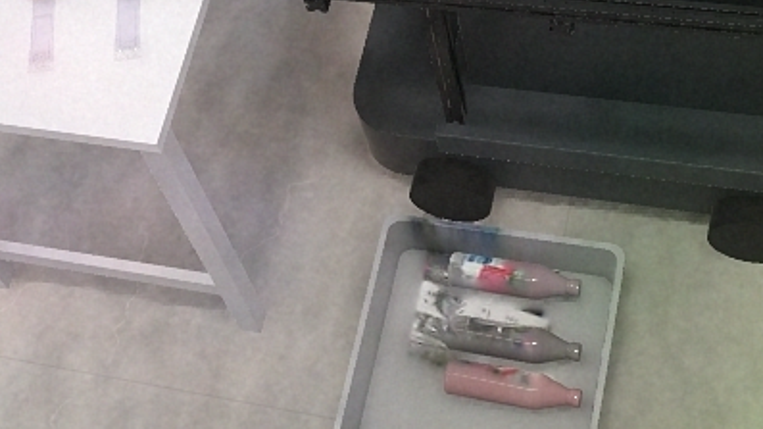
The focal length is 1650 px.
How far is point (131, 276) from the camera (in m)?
2.805
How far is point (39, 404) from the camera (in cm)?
288.0
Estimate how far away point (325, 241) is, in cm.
290.6
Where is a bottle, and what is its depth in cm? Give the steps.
Position in the image: (510, 347)
Endpoints: (446, 331), (582, 352)
Size in the image = sqrt((582 - 446)^2 + (352 - 331)^2) = 138 px
Actual size: about 21.7 cm
Distance = focal length * actual size / size in the image = 1650 * 21.7 / 138 = 259.5 cm
